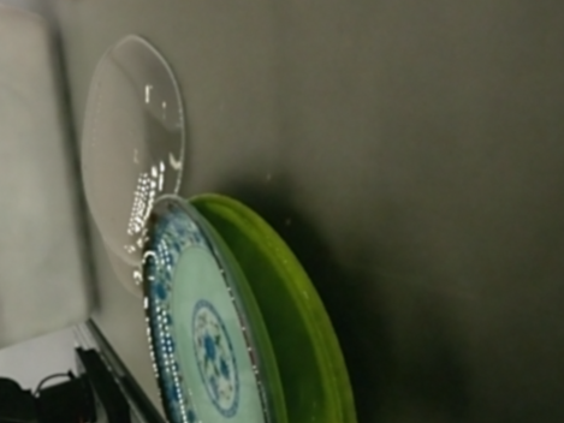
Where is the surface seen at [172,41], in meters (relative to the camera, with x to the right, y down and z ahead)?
(-0.062, -0.088, 0.201)

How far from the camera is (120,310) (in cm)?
35.3

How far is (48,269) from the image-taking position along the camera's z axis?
0.395 meters

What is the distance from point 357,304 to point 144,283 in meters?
0.137

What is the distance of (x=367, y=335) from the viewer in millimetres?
116

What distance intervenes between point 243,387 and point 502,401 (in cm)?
8.4

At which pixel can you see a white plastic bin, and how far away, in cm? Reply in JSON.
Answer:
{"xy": [5, 228], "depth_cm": 36.6}

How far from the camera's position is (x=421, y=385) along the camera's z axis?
102 mm

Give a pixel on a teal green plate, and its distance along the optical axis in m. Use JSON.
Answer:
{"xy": [185, 251], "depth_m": 0.168}

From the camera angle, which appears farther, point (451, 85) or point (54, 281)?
point (54, 281)

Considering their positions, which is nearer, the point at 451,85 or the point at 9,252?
the point at 451,85

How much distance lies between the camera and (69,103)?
1.385 feet

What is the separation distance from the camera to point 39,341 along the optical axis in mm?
652

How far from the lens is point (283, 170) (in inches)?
5.56

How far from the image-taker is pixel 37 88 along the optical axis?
1.292ft

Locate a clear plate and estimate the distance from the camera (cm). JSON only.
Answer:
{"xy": [140, 144], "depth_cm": 20.0}

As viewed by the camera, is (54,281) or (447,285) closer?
(447,285)

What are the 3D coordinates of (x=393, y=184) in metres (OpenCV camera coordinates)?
(0.030, -0.006, 0.106)

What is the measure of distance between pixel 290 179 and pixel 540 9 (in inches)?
3.12

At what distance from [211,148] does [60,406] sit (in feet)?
1.356
